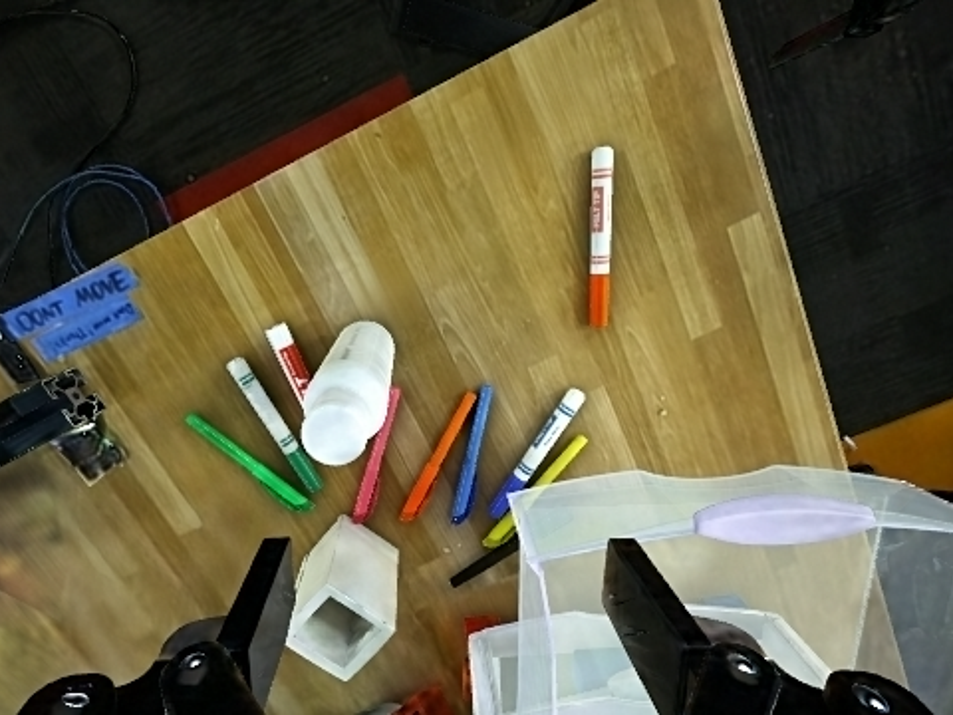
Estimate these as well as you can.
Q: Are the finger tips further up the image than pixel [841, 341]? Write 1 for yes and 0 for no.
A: 0.
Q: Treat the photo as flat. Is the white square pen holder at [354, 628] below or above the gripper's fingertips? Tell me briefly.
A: The white square pen holder at [354, 628] appears below the gripper's fingertips in the photo.
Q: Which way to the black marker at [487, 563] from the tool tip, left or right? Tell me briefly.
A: Right, judging by the image.
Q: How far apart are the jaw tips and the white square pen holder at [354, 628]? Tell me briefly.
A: Close to 0.344 metres.
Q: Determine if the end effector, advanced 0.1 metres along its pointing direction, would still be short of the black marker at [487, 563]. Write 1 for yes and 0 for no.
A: 1
